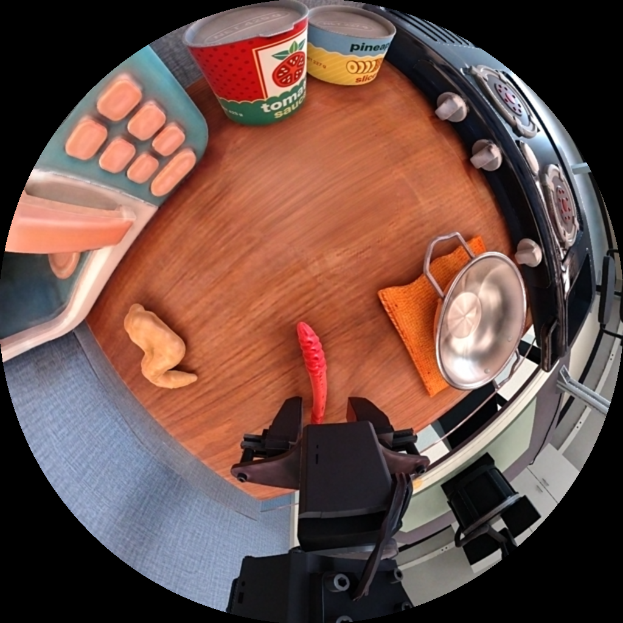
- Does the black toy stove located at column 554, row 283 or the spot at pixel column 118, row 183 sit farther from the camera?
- The black toy stove located at column 554, row 283 sits farther back.
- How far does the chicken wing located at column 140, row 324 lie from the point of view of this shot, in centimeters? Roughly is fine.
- Maybe 12cm.
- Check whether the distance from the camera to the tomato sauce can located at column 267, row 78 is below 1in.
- no
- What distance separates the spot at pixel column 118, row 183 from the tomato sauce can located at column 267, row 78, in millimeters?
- My estimate is 99mm.
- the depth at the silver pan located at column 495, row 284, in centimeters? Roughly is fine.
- The depth is 13cm.
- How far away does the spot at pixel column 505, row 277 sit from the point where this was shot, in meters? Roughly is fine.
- Roughly 0.11m.
